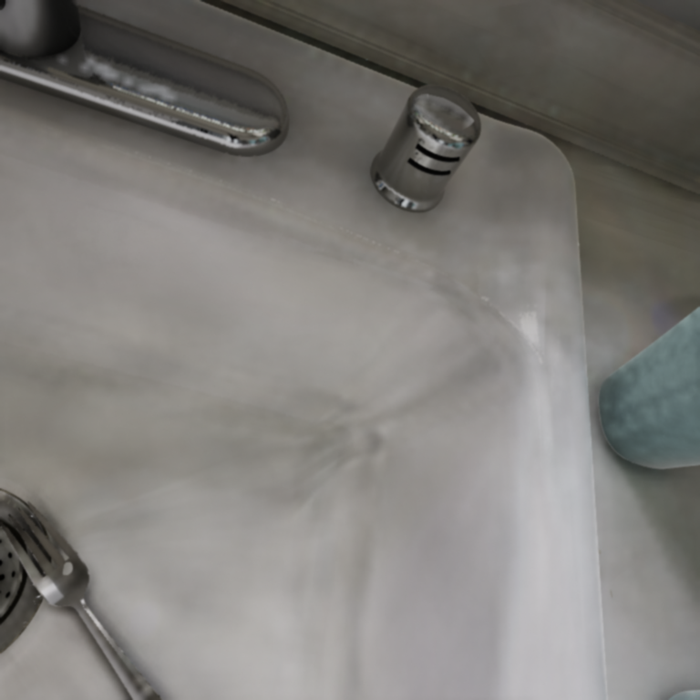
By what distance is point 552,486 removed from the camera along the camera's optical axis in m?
0.251

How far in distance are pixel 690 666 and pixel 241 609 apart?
25.9 centimetres

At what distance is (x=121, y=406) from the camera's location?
39.6 cm

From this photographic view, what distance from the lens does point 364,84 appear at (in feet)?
1.088

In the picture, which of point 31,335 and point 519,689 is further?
point 31,335

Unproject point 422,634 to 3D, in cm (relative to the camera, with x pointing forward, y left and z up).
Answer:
(28.7, -3.8, -14.9)

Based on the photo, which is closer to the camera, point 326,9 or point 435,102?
point 435,102

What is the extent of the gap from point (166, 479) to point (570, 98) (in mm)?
392

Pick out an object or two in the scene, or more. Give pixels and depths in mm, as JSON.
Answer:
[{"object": "fork", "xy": [54, 591], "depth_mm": 345}, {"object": "chrome air gap cap", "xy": [412, 150], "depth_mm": 278}]

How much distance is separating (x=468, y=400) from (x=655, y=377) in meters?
0.095

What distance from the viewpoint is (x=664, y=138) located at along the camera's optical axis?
402 millimetres

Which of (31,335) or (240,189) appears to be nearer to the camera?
(240,189)

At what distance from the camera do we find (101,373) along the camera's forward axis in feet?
1.291

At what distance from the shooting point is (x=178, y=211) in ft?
0.912

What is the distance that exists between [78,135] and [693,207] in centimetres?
41.8

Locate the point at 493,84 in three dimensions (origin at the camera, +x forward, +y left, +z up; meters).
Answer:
(0.383, -0.100, 0.186)

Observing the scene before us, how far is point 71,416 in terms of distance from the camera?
0.385 m

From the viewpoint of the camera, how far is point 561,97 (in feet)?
1.263
